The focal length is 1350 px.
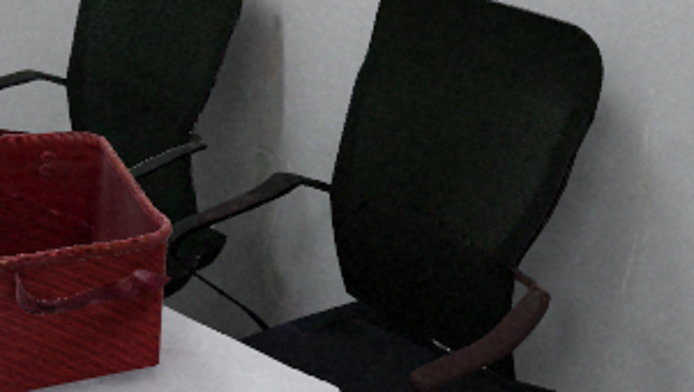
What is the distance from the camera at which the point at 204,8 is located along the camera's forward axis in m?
2.511

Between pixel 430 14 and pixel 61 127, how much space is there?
1.278 metres

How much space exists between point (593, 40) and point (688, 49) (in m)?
0.135

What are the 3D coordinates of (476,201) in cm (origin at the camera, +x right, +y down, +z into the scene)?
(19.6, 0.8, 205.5)

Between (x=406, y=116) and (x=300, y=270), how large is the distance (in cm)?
60.1

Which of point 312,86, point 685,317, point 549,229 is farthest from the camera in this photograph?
point 312,86

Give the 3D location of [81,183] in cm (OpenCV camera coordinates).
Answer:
(-34.5, -1.5, 182.3)

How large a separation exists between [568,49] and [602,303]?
1.410 ft

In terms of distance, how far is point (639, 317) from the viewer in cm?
208.1

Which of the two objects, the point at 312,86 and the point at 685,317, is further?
the point at 312,86

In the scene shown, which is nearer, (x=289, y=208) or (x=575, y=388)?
(x=575, y=388)

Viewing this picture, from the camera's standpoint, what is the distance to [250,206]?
2204 millimetres

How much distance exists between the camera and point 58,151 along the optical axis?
1806 mm

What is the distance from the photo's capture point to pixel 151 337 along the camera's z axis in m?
1.564

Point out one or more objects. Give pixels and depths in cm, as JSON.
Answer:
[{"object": "red woven basket", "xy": [44, 247], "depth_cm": 183.1}]

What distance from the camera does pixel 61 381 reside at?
1.541 m

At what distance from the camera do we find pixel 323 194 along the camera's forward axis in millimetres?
2555

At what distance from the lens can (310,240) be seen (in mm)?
2621
